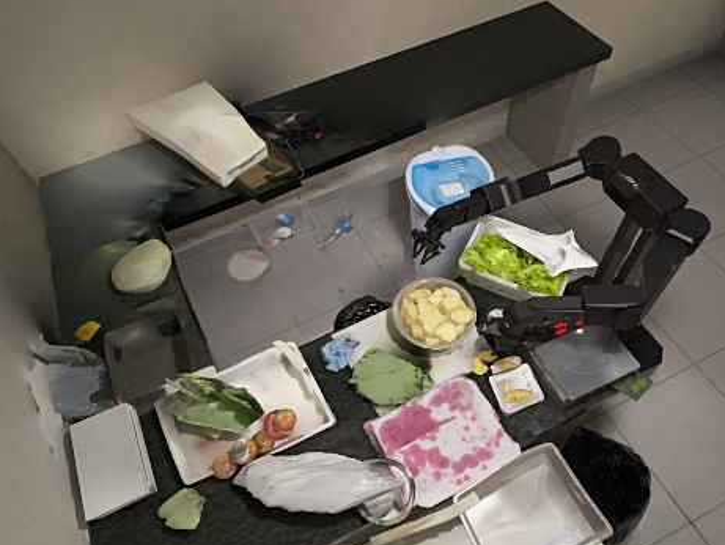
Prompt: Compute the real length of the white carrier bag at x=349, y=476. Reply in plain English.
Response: In the real world, the longest dimension of the white carrier bag at x=349, y=476 is about 0.55 m.

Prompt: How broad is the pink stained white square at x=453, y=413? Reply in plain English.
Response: Measured across, the pink stained white square at x=453, y=413 comes to 0.36 m.

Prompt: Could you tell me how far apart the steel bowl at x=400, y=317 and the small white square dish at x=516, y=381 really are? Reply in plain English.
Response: A string stretched from the steel bowl at x=400, y=317 to the small white square dish at x=516, y=381 would measure 0.47 m.

